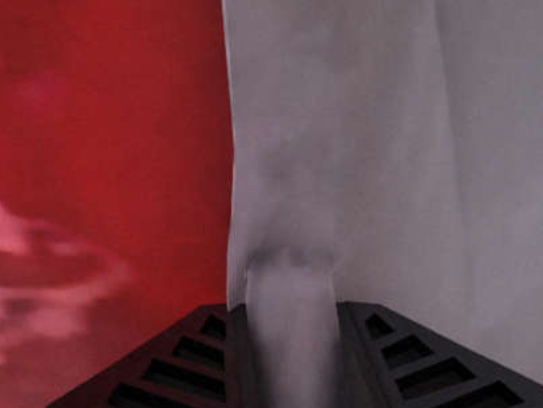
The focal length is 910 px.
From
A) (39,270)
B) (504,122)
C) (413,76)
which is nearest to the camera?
(413,76)

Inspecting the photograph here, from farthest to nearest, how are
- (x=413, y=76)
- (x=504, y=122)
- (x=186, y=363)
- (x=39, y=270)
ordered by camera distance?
(x=39, y=270)
(x=504, y=122)
(x=413, y=76)
(x=186, y=363)

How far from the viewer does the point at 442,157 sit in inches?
4.38

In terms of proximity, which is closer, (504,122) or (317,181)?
(317,181)

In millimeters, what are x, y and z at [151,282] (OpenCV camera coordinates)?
(-25, 16, 187)

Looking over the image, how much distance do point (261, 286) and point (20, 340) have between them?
0.127 m

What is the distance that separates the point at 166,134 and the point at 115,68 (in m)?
0.016

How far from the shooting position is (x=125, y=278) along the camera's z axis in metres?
0.187

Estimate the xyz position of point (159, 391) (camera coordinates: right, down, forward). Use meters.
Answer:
(-0.009, 0.015, 0.072)

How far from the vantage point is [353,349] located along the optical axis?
0.263ft

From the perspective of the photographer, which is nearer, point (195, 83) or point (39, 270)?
point (195, 83)

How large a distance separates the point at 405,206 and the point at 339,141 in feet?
0.060

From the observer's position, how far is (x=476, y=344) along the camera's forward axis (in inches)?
5.32

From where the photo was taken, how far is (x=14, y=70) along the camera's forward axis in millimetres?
159

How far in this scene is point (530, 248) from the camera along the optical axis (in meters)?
0.136

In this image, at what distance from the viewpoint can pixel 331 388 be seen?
0.081 metres

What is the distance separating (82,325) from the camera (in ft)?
0.640

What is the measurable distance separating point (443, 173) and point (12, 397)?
0.136m

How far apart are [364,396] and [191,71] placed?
95 millimetres

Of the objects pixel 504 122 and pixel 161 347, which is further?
pixel 504 122

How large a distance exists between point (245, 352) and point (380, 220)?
0.027 m

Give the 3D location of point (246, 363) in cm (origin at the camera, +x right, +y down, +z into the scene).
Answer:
(-0.2, 1.3, 7.7)

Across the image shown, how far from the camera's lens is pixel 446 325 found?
12.3 cm
